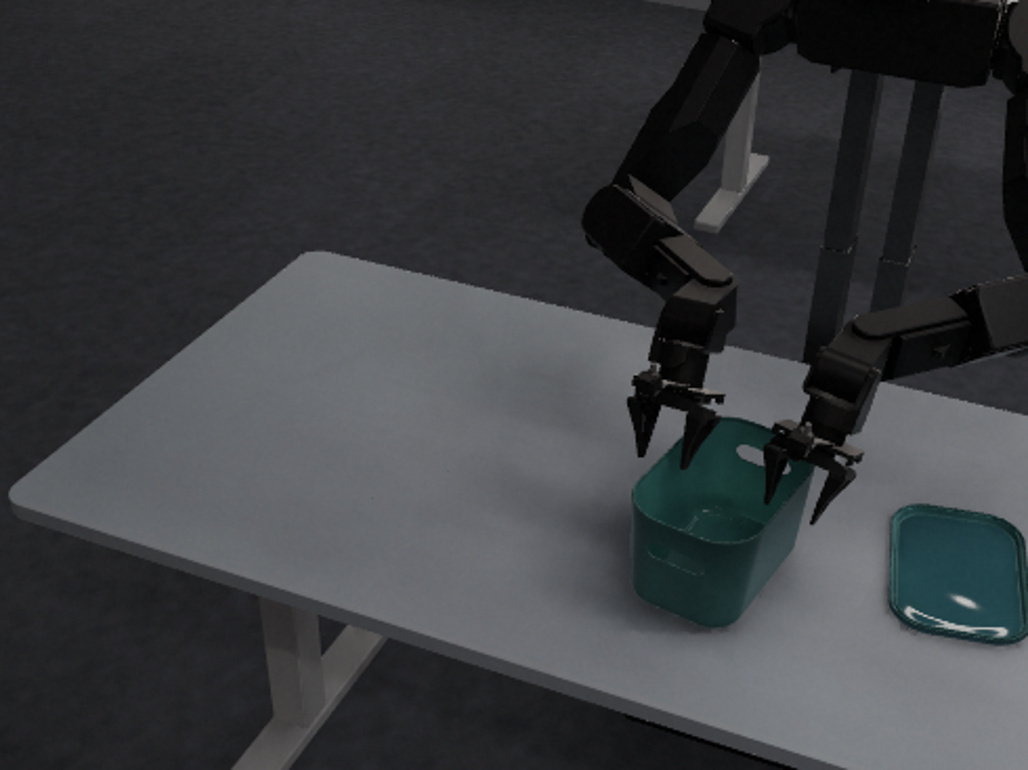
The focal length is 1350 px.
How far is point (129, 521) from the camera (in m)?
1.762
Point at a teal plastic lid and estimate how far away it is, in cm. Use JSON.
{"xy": [982, 601], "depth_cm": 169.7}
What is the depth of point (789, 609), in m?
1.674
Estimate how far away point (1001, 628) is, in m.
1.658
